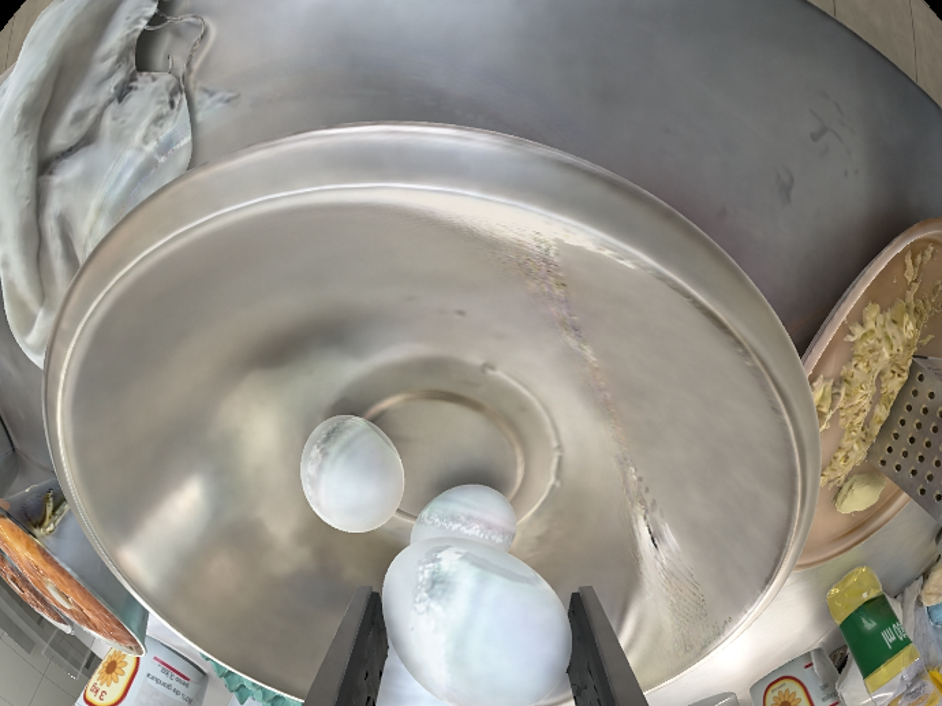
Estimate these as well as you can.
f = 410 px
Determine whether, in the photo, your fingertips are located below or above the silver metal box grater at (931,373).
below

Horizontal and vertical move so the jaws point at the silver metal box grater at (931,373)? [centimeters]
28.7 right and 6.5 up

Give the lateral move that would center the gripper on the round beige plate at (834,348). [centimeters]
19.4 right

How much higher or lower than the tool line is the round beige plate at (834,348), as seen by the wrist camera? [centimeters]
7.2 up

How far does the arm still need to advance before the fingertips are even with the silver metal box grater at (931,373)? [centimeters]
5.4

